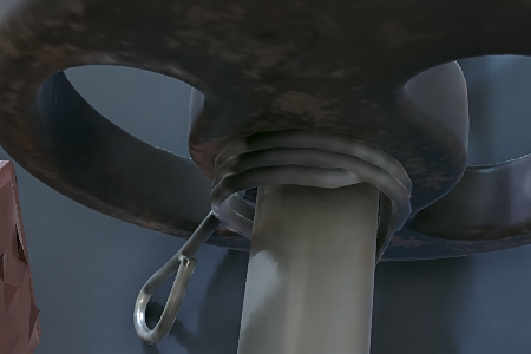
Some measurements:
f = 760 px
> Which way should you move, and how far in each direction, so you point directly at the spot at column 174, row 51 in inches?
left 0.9 inches and up 0.4 inches
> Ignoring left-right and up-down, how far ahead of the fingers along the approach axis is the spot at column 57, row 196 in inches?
6.3 inches
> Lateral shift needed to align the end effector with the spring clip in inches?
right 0.3 inches
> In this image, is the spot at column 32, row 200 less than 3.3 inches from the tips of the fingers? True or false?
false
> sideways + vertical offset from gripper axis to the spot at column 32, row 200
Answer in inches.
left 3.7 inches and down 2.2 inches
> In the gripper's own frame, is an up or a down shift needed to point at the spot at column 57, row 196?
down
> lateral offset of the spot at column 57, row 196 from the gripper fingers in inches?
left 3.3 inches
